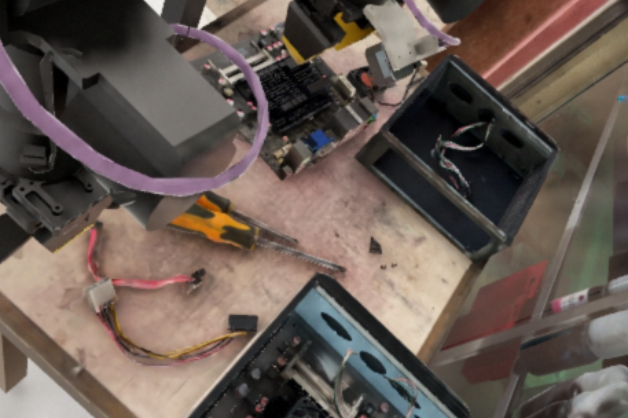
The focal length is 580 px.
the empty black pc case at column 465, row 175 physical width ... 7.5 in
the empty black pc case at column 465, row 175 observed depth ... 29.0 in
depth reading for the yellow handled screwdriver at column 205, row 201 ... 21.7 in
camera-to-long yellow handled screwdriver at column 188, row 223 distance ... 20.8 in
